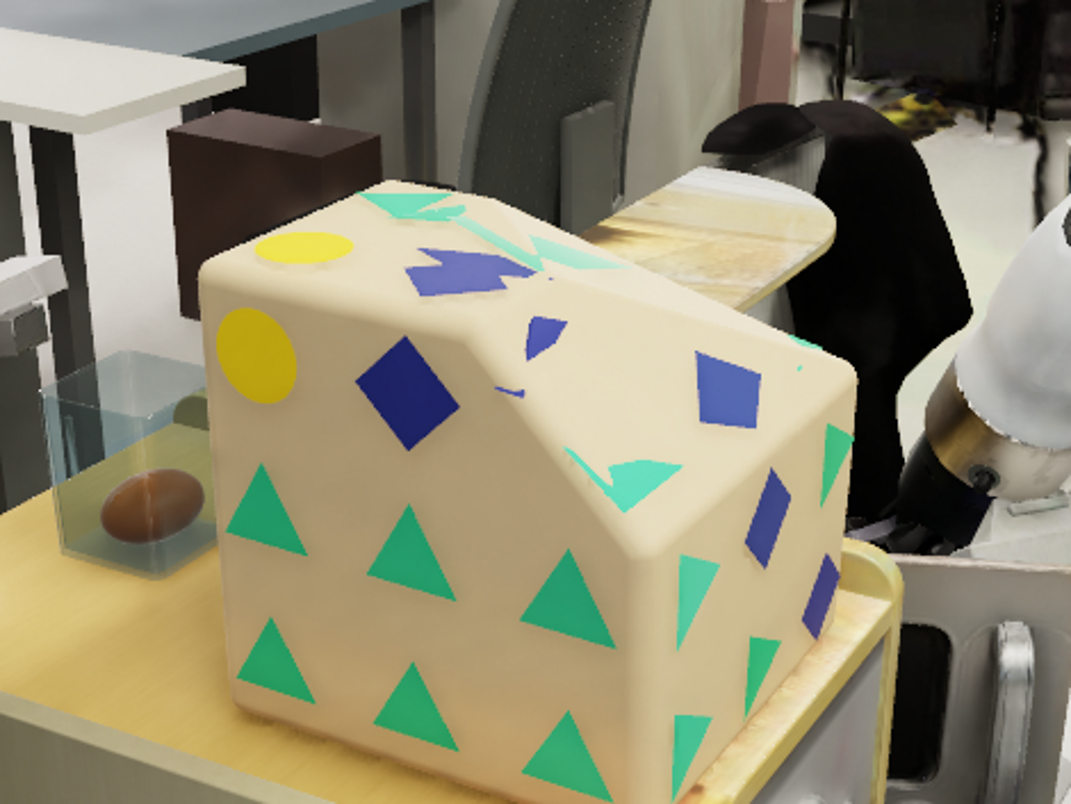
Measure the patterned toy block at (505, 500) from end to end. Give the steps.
Real span ≈ 25.6 cm
Opposite edges: (207, 401), (835, 611)
Span in pixels = √((835 − 207)² + (611 − 401)²) = 662 px
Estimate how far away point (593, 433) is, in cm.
61.4
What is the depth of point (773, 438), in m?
0.678
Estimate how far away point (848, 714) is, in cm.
79.8
